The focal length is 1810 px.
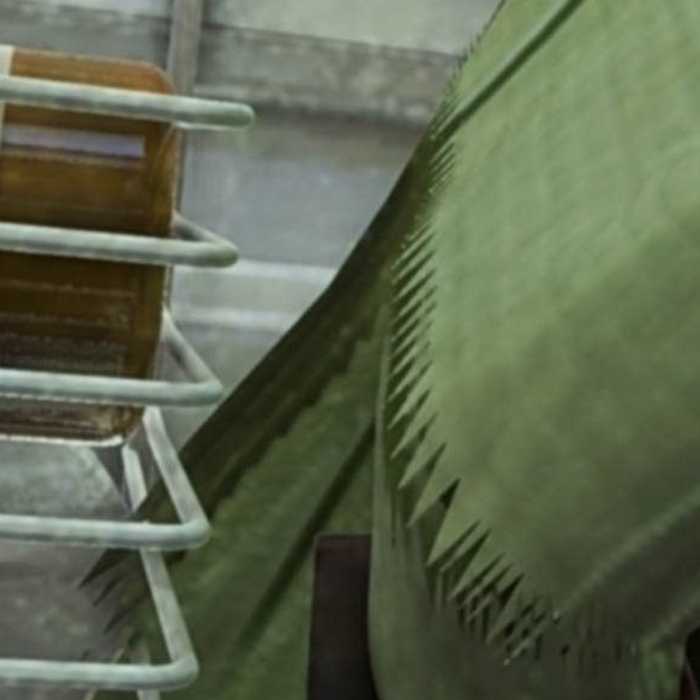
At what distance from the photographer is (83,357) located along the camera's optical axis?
188mm

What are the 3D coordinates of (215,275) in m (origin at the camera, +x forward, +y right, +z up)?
(0.292, -0.022, 0.012)

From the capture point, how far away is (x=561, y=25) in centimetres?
16.6

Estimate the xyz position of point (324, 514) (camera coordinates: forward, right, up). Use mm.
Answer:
(249, -3, -22)

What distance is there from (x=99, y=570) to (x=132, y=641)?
0.035 feet

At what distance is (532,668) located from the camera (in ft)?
0.370

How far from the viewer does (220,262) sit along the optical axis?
167 mm

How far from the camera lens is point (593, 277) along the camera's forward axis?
0.373 ft

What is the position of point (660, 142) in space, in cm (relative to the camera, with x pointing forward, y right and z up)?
(12.6, 2.2, 1.5)

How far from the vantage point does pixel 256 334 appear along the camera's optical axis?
11.47 inches

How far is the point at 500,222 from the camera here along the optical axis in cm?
13.6

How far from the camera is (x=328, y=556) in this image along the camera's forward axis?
152mm

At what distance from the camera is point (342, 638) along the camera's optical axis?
142 millimetres
